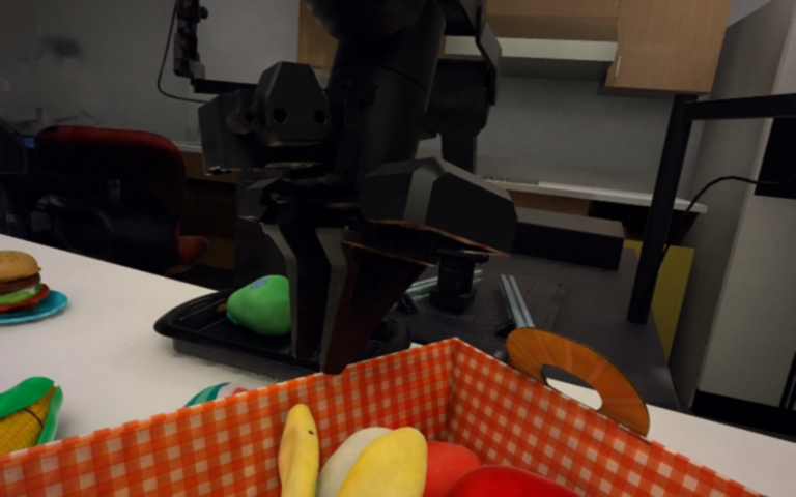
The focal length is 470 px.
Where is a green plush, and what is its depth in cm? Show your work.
Location: (267, 296)
Endpoints: (252, 282), (254, 331)
Size in pixels = √((254 − 252)² + (331 − 282)²) = 49 px
True size ≈ 5.3 cm
Depth = focal length × true size / size in pixels = 470 × 5.3 / 49 = 50.8 cm
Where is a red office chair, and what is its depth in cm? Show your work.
Location: (69, 154)
Endpoints: (108, 179), (113, 128)
Size in pixels = √((113 − 108)² + (179 − 128)²) = 51 px
True size ≈ 18.4 cm
Depth = focal length × true size / size in pixels = 470 × 18.4 / 51 = 169.6 cm
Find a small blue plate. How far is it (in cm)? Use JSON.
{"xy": [43, 307], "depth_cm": 53.9}
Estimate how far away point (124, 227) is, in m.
1.737
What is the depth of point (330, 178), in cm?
23.1
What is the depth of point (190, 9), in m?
0.709
